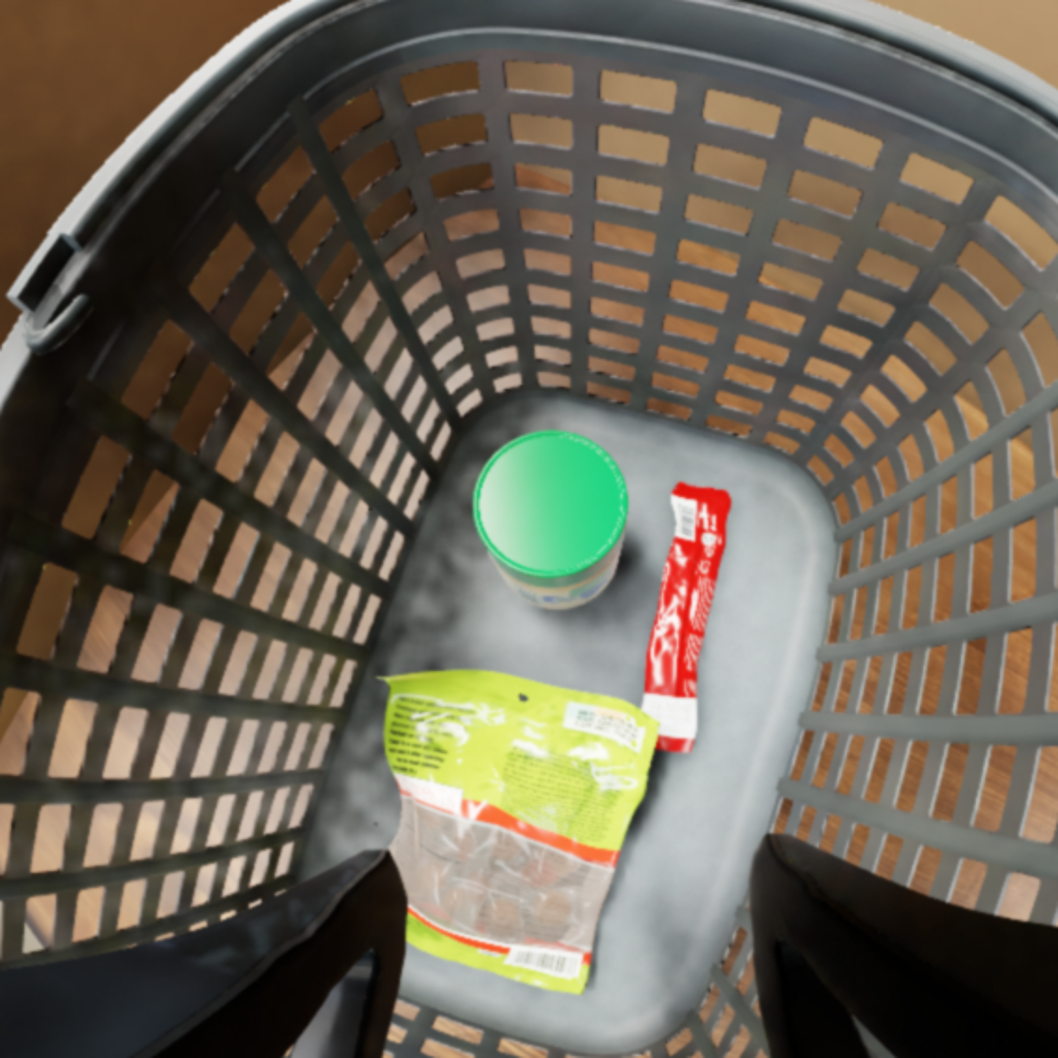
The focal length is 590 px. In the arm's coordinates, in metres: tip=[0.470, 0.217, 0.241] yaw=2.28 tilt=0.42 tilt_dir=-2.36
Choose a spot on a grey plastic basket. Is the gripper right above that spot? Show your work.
Grey plastic basket: at (6, 535)
Spot straight below the gripper: (578, 755)
Offset right in the picture: about -0.129 m
Offset up in the picture: about 0.050 m
Picture right, in the arm's axes = (cos(yaw), sin(yaw)) = (cos(2.28), sin(2.28)) = (-0.651, 0.759)
Picture up, in the arm's axes = (-sin(yaw), cos(yaw)) = (-0.759, -0.651)
Move = offset right * picture right + offset up * picture up = -0.129 * (-0.651, 0.759) + 0.050 * (-0.759, -0.651) = (0.046, -0.130) m
New position = tip + move = (0.470, 0.217) + (0.046, -0.130) = (0.516, 0.087) m
Distance to move = sqrt(0.046^2 + (-0.130)^2) = 0.138 m
Lined up (within 0.02 m)? 0.138 >= 0.02, so no
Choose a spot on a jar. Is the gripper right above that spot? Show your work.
Jar: at (561, 602)
Spot straight below the gripper: (578, 755)
Offset right in the picture: about -0.008 m
Offset up in the picture: about 0.075 m
Picture right, in the arm's axes = (cos(yaw), sin(yaw)) = (cos(2.28), sin(2.28)) = (-0.651, 0.759)
Picture up, in the arm's axes = (-sin(yaw), cos(yaw)) = (-0.759, -0.651)
Move = offset right * picture right + offset up * picture up = -0.008 * (-0.651, 0.759) + 0.075 * (-0.759, -0.651) = (-0.052, -0.055) m
New position = tip + move = (0.470, 0.217) + (-0.052, -0.055) = (0.418, 0.162) m
Distance to move = sqrt((-0.052)^2 + (-0.055)^2) = 0.076 m
Lined up (within 0.02 m)? 0.076 >= 0.02, so no
